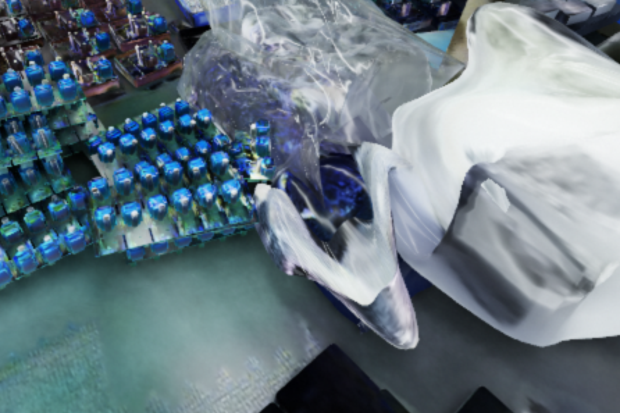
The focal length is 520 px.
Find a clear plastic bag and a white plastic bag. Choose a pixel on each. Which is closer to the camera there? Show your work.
Clear plastic bag: pixel (223, 86), depth: about 77.1 cm
White plastic bag: pixel (573, 239), depth: about 50.9 cm
Compare the depths: 50.9 < 77.1
Closer: white plastic bag
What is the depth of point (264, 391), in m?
0.570
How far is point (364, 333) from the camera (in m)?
0.621
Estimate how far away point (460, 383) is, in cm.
59.1
